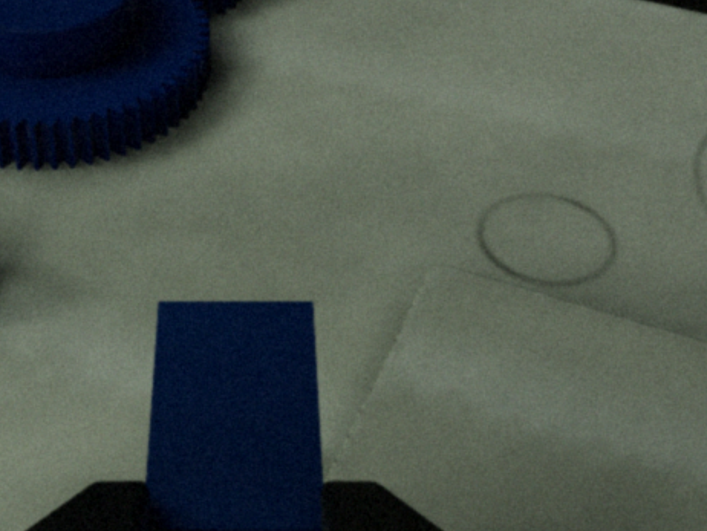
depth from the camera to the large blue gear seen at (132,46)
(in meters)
approx. 0.249 m
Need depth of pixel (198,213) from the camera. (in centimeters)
approx. 23.1 cm
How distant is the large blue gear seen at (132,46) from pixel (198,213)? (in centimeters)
approx. 4.1 cm
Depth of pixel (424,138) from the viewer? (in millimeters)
approx. 250 mm
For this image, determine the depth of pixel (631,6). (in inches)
approx. 11.3 in
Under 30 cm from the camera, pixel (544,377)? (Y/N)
Y
